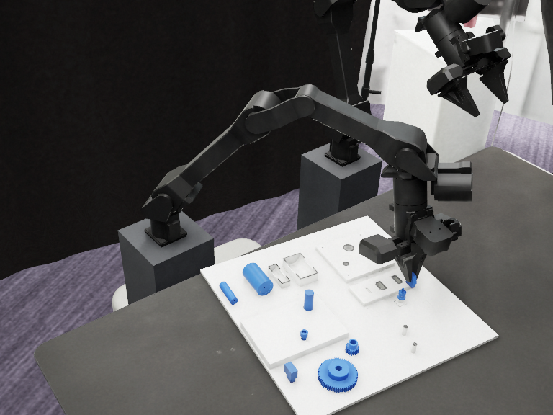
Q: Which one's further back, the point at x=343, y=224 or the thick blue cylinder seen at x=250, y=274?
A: point at x=343, y=224
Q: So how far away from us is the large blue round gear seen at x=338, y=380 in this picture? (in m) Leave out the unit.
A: 1.0
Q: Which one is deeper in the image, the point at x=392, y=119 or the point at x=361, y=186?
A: point at x=392, y=119
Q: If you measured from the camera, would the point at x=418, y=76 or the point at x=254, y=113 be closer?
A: point at x=254, y=113
